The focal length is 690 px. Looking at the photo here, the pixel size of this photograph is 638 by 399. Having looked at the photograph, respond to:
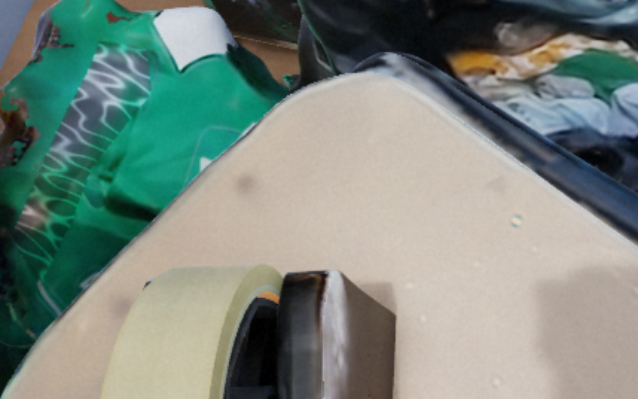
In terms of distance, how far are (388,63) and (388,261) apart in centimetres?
9.7

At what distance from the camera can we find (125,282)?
28.4 centimetres

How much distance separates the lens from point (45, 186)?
2.116ft

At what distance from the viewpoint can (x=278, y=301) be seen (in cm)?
19.3

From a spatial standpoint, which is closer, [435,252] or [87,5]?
[435,252]

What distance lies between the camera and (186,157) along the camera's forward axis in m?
0.65

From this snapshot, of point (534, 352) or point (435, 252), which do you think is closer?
point (534, 352)

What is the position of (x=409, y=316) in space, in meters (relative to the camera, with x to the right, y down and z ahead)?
(0.034, 0.044, 0.254)

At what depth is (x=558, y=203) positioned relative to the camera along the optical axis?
25.7cm

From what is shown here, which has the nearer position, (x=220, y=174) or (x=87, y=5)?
(x=220, y=174)

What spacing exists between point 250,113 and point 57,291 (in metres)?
0.23

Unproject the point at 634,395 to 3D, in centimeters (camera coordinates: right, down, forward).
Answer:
(11.1, 6.9, 22.6)

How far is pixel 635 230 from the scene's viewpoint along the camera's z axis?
0.26 m

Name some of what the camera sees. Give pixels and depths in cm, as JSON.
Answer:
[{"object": "black tape dispenser", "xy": [323, 381], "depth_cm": 18.0}]

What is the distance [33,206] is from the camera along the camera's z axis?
0.64m

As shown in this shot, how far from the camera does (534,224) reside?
256 mm

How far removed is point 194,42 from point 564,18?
0.36m

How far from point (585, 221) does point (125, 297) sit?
18.1cm
